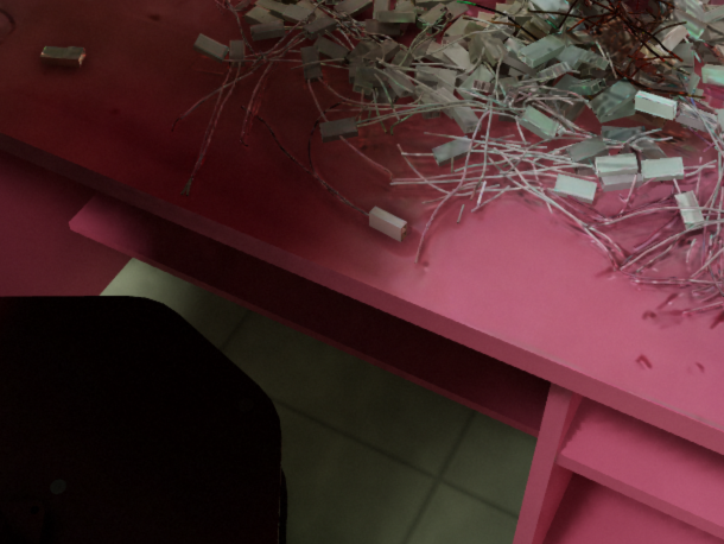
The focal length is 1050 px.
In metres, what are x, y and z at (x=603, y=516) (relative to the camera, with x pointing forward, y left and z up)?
(0.841, -0.185, -0.187)

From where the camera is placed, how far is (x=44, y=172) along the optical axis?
1115mm

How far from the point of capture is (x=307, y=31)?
62.0 centimetres

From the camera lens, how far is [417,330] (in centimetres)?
110.0

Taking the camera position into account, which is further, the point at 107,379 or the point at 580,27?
the point at 107,379

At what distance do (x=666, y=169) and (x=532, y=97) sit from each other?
78 millimetres

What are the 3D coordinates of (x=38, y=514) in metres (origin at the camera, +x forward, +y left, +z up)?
(0.765, 0.236, -0.177)

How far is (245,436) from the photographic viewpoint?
2.698 ft

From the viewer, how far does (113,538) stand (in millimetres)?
767

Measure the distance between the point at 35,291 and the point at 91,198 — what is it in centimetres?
12.7

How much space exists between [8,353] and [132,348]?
104 mm

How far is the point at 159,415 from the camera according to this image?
0.833 metres

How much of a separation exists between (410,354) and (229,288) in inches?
8.25

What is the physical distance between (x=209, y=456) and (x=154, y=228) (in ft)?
1.443

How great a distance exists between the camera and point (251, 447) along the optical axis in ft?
2.678

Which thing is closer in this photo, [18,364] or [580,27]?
[580,27]

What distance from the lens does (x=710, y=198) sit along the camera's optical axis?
0.542 metres

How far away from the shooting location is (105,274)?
131.3 cm

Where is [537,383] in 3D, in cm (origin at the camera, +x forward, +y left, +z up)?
(106.1, -17.2, -10.9)

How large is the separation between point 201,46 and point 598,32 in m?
0.226
